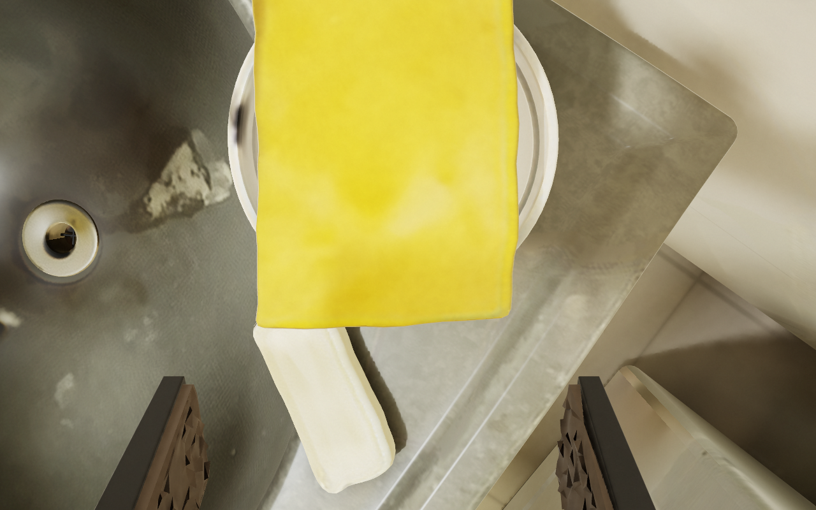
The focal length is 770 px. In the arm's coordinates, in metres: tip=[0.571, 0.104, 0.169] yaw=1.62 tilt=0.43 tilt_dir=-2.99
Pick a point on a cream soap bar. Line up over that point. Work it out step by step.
Cream soap bar: pixel (336, 386)
Going straight down, the gripper lands at: (416, 284)
Gap right in the picture ≈ -0.035 m
Gap up in the picture ≈ -0.043 m
Picture right, in the arm's axes = (cos(yaw), sin(yaw)) = (cos(1.62), sin(1.62)) = (-0.049, 0.999)
Picture up, in the arm's axes = (-sin(yaw), cos(yaw)) = (-0.999, -0.049)
Move = gap right * picture right + gap up * picture up = -0.035 * (-0.049, 0.999) + (-0.043) * (-0.999, -0.049) = (0.045, -0.033) m
Target = tip + move = (0.571, 0.104) + (0.045, -0.033) = (0.616, 0.071) m
Length of the move = sqrt(0.045^2 + (-0.033)^2) = 0.056 m
Lined up before moving (within 0.02 m)? 0.056 >= 0.02, so no
